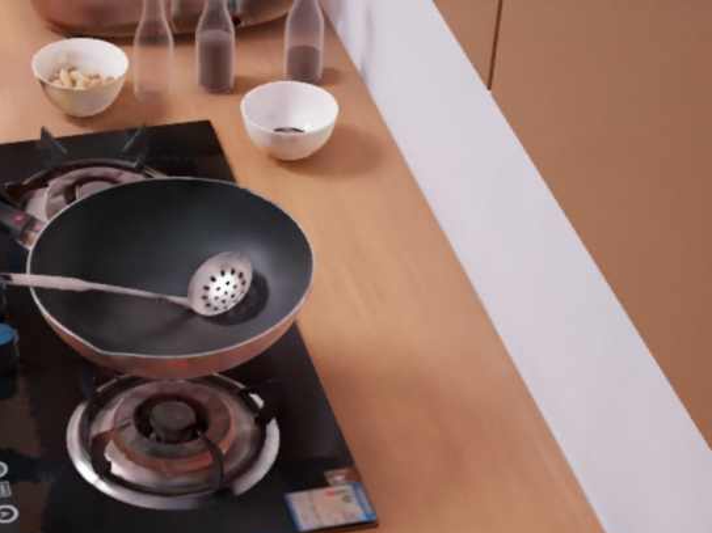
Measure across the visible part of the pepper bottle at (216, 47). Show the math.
Real size: about 4.9 cm
Edges: (195, 47), (234, 47)
Apparent size = 234 - 195 = 39 px
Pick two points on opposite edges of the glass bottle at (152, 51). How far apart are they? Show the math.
Real size: about 4.8 cm
Edges: (134, 51), (173, 51)
Apparent size = 173 - 134 = 39 px
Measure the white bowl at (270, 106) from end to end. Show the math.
Real size: about 10.9 cm
Edges: (244, 121), (335, 121)
Apparent size = 335 - 244 = 91 px
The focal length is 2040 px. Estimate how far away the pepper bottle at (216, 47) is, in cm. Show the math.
Depth = focal length * real size / apparent size = 2040 * 4.9 / 39 = 256.3 cm
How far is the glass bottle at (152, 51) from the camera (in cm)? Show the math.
Depth = focal length * real size / apparent size = 2040 * 4.8 / 39 = 251.1 cm
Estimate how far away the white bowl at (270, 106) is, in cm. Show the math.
Depth = focal length * real size / apparent size = 2040 * 10.9 / 91 = 244.4 cm
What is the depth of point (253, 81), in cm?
260.1
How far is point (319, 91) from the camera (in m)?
2.48
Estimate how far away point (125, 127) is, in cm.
251.6
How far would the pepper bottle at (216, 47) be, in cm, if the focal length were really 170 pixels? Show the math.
Depth = focal length * real size / apparent size = 170 * 4.9 / 39 = 21.4 cm
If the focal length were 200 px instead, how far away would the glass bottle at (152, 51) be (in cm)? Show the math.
Depth = focal length * real size / apparent size = 200 * 4.8 / 39 = 24.6 cm
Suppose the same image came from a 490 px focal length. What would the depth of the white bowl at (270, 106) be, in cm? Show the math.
Depth = focal length * real size / apparent size = 490 * 10.9 / 91 = 58.7 cm
